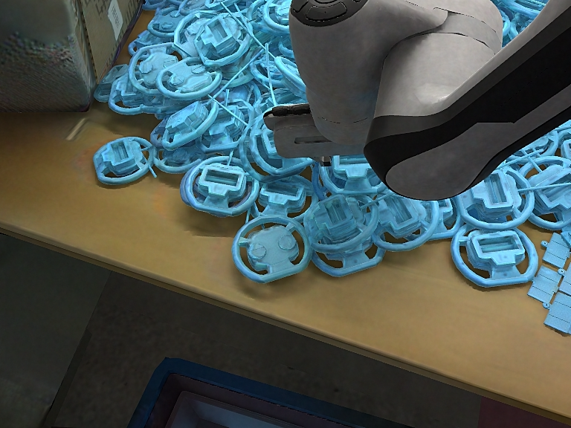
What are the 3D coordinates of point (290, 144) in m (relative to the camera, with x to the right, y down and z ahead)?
(0.006, -0.084, 0.571)

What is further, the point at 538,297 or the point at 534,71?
the point at 538,297

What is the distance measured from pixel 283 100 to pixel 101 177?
12.57 inches

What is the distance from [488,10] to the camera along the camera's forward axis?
14.88 inches

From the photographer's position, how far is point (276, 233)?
649 mm

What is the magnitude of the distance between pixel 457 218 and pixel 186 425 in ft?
2.441

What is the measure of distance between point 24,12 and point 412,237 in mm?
666

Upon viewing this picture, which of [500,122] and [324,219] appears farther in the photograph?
[324,219]

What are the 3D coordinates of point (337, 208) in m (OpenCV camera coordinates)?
(0.071, -0.008, 0.641)

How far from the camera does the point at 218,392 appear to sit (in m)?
0.936

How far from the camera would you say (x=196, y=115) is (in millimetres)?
715

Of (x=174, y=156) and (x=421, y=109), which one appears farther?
(x=174, y=156)

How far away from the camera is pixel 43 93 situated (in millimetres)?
865

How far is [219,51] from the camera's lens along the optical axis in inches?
30.15

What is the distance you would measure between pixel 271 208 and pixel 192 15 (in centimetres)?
40.4

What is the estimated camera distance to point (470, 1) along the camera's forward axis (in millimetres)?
374

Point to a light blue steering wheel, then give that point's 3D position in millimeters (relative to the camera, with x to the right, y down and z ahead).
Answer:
(331, 215), at (62, 2, 635)

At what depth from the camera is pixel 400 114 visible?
35.5cm
